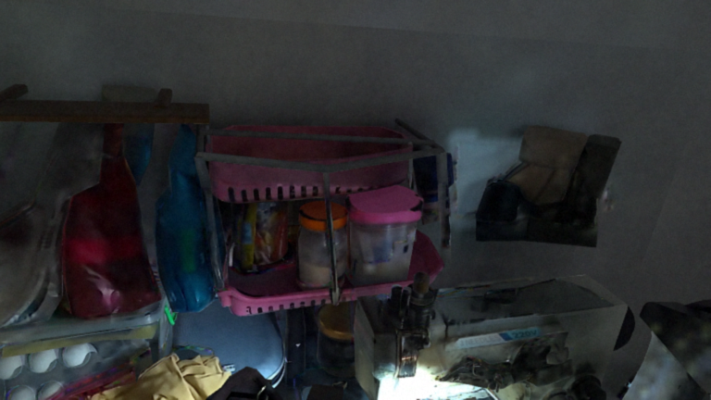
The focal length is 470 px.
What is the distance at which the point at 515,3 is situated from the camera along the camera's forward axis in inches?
37.59

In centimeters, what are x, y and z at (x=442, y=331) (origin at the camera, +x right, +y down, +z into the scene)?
(11.1, 16.6, 59.9)

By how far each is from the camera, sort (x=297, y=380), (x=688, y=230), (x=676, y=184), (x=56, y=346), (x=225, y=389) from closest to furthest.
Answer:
(x=225, y=389), (x=56, y=346), (x=297, y=380), (x=676, y=184), (x=688, y=230)

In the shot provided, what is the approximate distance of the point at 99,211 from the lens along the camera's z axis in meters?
0.724

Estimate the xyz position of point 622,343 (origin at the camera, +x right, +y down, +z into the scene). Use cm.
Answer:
(41.2, 22.1, 73.0)

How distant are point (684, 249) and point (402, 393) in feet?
4.000

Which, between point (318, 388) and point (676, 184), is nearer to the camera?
point (318, 388)

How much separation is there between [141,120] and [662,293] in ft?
5.085

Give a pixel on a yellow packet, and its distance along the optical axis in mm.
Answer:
(249, 220), 803 mm

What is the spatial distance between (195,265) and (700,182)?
1359 millimetres

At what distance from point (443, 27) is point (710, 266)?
4.019 feet

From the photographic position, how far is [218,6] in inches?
31.66

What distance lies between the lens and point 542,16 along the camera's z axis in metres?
0.983

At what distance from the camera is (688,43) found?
1120mm

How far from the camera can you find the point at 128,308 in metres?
0.779

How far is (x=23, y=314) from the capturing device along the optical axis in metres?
0.728

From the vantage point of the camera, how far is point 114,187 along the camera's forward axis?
2.364ft

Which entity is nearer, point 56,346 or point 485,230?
point 56,346
